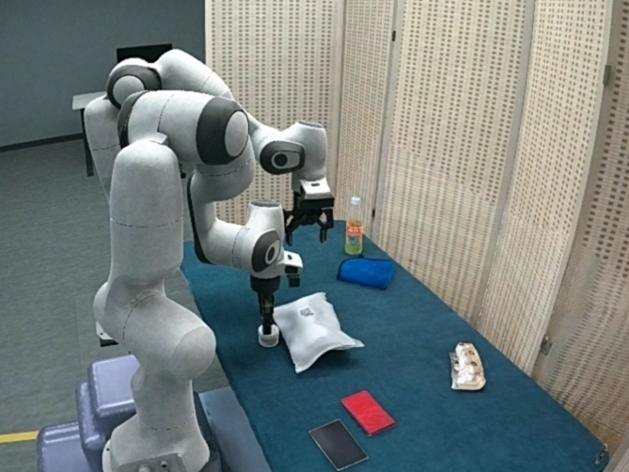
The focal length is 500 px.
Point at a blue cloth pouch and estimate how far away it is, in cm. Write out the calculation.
Pixel: (374, 268)
Edges: (339, 266), (391, 274)
Size in pixels = √((391 - 339)² + (274 - 266)²) = 53 px
Actual size ≈ 17.5 cm
Distance = focal length × actual size / size in pixels = 500 × 17.5 / 53 = 165.1 cm
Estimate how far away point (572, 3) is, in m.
0.94
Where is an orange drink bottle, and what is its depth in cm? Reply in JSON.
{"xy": [353, 226], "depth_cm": 168.2}
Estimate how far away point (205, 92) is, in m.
1.05
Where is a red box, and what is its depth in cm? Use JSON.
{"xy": [369, 413], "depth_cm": 106.0}
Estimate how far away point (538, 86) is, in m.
1.19
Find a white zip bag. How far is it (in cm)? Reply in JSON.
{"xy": [320, 305], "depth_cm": 131.9}
